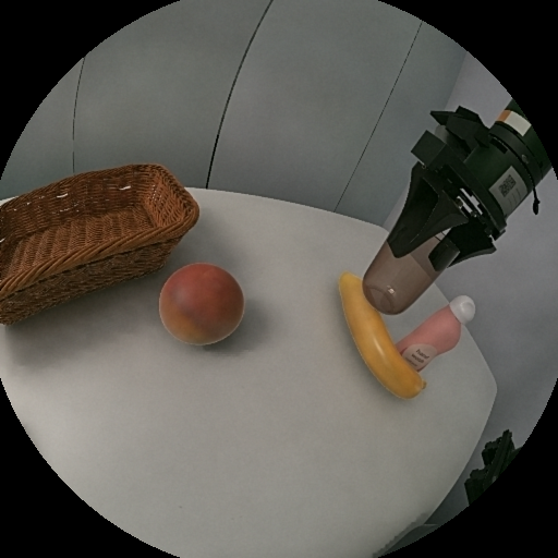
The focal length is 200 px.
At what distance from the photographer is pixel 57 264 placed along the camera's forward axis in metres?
0.077

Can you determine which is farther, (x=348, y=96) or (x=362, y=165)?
(x=362, y=165)

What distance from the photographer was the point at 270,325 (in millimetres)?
195

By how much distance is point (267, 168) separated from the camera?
49.8cm

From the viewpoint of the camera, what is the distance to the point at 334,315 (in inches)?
9.16

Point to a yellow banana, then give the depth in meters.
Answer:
(387, 367), 0.159 meters

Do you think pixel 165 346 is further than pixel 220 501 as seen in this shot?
Yes

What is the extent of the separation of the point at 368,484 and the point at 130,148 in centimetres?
70.2

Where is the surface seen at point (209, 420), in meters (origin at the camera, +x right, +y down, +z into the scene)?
(-0.049, 0.100, 0.115)

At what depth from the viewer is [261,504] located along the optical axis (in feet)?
0.250

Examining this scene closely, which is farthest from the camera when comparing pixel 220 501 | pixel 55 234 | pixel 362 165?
pixel 362 165

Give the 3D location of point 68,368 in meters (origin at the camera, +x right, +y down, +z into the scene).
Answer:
(-0.167, 0.071, 0.087)

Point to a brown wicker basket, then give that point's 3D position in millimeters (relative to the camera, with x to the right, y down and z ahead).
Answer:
[63,255], at (-145, -16, 81)

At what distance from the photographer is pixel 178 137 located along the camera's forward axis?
1.222 ft

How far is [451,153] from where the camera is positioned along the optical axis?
6.6 cm

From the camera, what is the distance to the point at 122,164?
34.9cm

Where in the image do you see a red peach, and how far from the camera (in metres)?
(187,293), 0.123 metres

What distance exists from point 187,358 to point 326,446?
133mm

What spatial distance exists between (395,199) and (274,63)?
24.10 inches

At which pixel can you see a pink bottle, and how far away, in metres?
[421, 347], 0.161 metres

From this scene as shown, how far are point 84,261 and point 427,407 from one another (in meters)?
0.365
